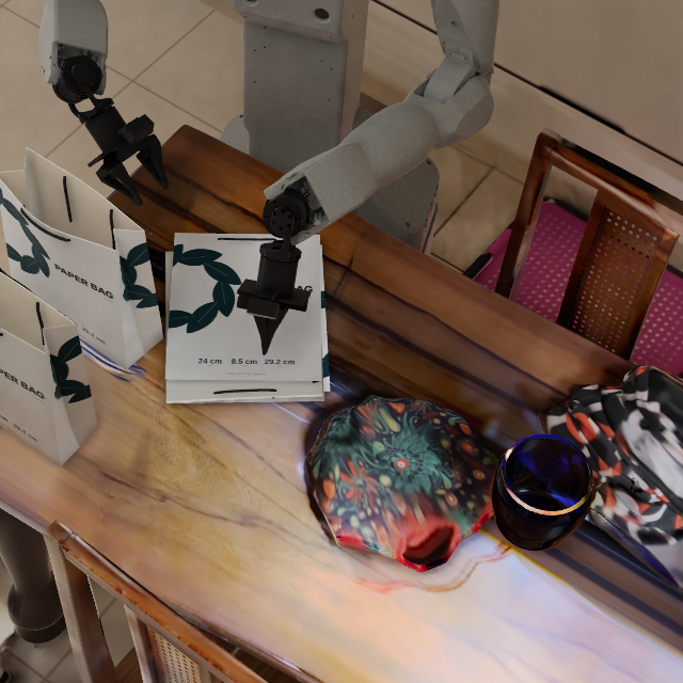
Give me the direct distance from the surface at (278,674) to the wooden chair located at (666,217). Tell me briefly.
About 0.97 m apart.
What's the camera's distance to the blue glass container located at (555,499)? Tell me briefly.
About 2.25 m.
Given the surface at (365,480) and the surface at (677,168), return the one farther from the camera. Answer in a sentence.
I think the surface at (677,168).
How far off is the surface at (278,674) from whoever took this picture? Tell me briefly.
Depth: 2.45 m.
